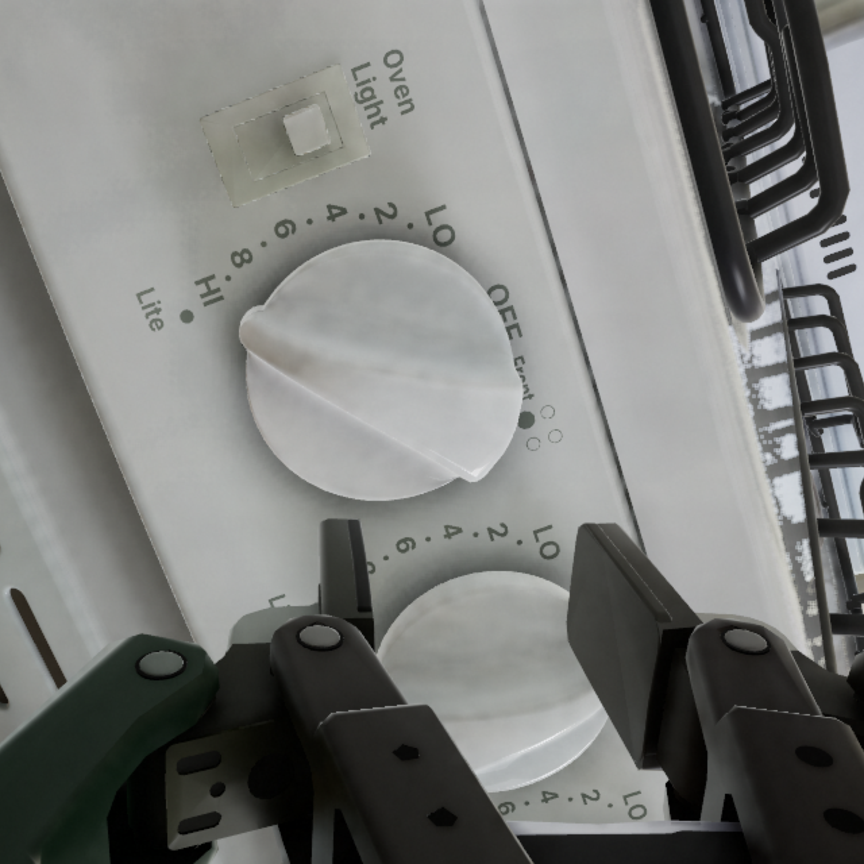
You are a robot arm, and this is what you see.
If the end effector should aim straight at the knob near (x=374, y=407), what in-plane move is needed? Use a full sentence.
Pointing the fingers straight at the knob near (x=374, y=407) calls for a shift of 0.6 inches left and 0.9 inches up.

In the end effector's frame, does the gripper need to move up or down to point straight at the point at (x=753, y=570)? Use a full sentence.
In the tool frame, pointing straight at the point at (x=753, y=570) requires the gripper to move down.

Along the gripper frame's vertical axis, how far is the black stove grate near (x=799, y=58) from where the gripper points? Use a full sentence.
The tool-frame vertical offset from the gripper line to the black stove grate near (x=799, y=58) comes out to 3.4 inches up.

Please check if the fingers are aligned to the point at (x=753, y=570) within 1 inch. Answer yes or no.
no

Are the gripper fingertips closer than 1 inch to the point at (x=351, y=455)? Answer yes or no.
no

